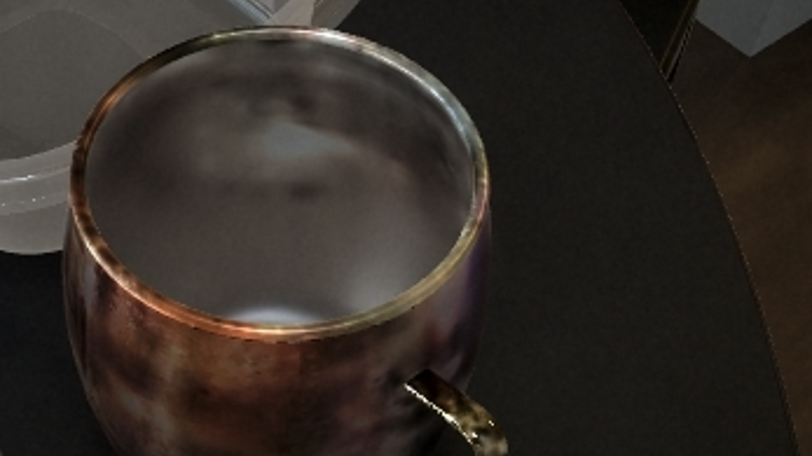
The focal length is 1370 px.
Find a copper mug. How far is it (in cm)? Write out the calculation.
Position in the image: (324, 368)
Edge pixels: (63, 289), (491, 289)
Apparent size = 491 − 63 = 428 px
True size ≈ 8.9 cm
Depth = focal length × true size / apparent size = 1370 × 8.9 / 428 = 28.5 cm
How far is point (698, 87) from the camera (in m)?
1.492
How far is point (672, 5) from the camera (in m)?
0.960
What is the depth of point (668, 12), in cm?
95.5
